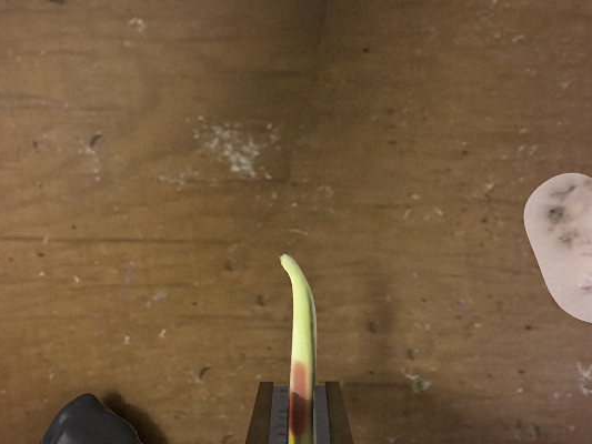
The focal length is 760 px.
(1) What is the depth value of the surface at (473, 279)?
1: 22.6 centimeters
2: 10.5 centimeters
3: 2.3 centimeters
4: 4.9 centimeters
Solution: 1
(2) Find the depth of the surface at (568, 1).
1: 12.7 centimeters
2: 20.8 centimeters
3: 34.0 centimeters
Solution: 2
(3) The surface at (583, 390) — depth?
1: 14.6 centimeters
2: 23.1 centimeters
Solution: 2
